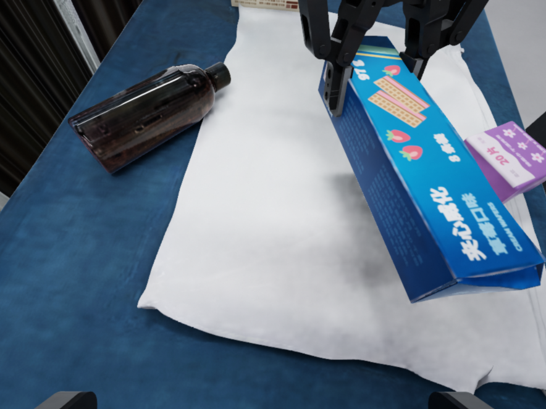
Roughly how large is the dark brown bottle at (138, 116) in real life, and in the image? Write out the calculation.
Physical size ≈ 16.1 cm
Endpoints: (86, 148), (209, 74)
Size in the image = √((209 - 86)² + (148 - 74)²) = 144 px
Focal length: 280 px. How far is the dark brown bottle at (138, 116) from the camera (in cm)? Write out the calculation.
Depth = focal length × physical size / size in the image = 280 × 16.1 / 144 = 31.3 cm
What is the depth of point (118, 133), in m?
0.284
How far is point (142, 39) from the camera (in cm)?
44.1
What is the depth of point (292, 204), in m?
0.293
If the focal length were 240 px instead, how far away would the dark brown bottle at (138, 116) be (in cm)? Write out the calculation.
Depth = focal length × physical size / size in the image = 240 × 16.1 / 144 = 26.8 cm
